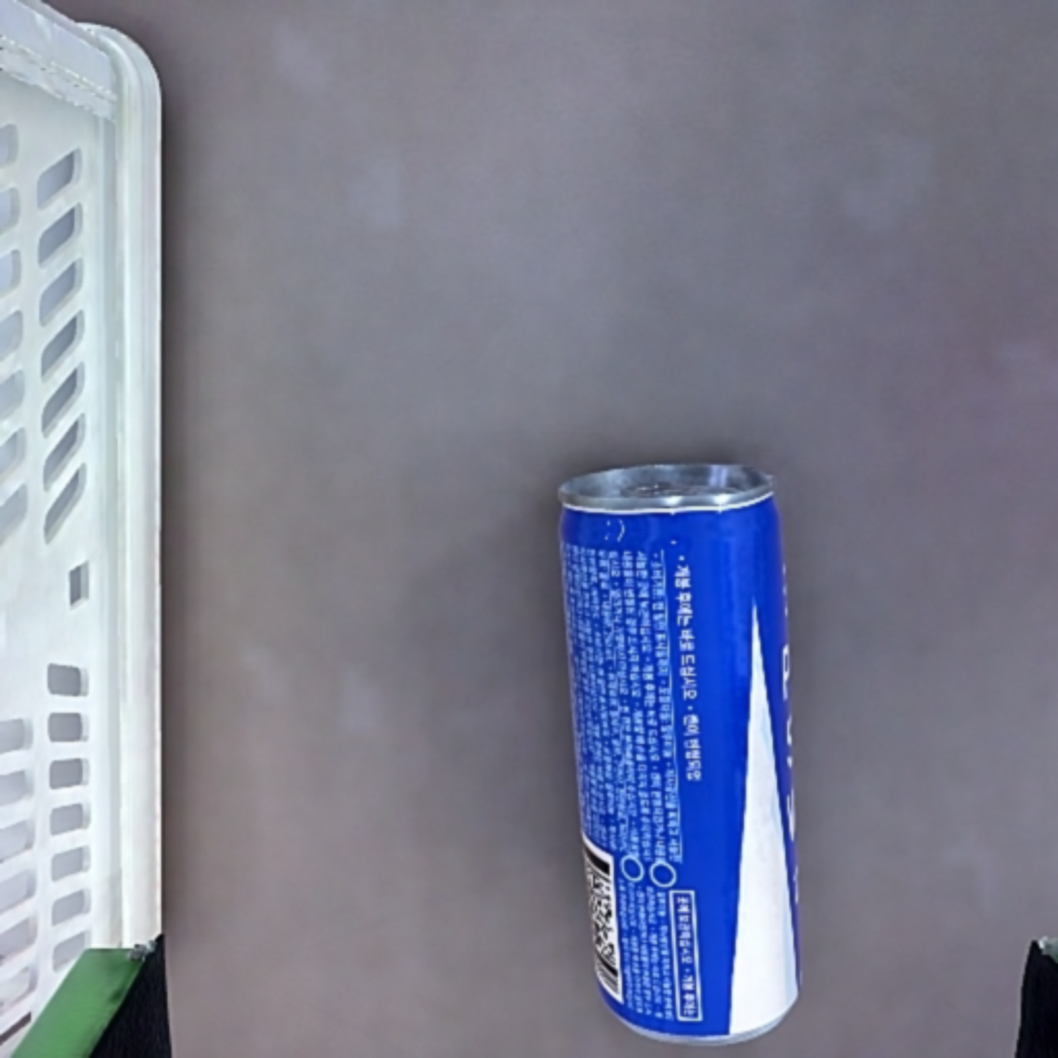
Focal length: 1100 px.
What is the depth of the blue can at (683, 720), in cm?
26.1
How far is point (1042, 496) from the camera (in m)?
0.286
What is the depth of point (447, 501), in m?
0.287
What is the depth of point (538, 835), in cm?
30.6
